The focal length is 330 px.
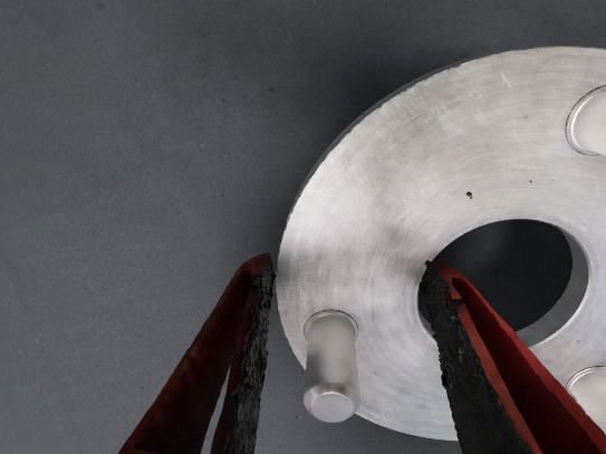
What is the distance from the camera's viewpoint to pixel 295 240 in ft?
0.308

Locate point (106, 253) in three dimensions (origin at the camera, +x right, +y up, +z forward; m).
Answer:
(-0.096, -0.012, 0.170)

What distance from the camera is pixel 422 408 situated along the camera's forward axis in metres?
0.123

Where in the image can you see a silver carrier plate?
(539, 123)

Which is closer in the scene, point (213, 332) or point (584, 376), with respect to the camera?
point (213, 332)

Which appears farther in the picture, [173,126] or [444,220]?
[173,126]

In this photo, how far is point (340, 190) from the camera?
3.38 inches

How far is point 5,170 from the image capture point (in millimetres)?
167

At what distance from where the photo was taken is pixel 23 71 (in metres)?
0.155

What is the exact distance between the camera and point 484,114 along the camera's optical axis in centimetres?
7.4

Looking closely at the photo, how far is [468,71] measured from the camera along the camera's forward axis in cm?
7.0

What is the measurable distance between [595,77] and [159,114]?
6.27 inches

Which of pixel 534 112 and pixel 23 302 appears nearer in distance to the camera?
pixel 534 112

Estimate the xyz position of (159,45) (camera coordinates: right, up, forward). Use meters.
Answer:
(-0.065, 0.083, 0.146)

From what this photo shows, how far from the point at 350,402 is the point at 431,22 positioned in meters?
0.146

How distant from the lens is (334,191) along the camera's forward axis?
0.283 feet

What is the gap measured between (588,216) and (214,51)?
0.152 metres

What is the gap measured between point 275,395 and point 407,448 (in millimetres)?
73
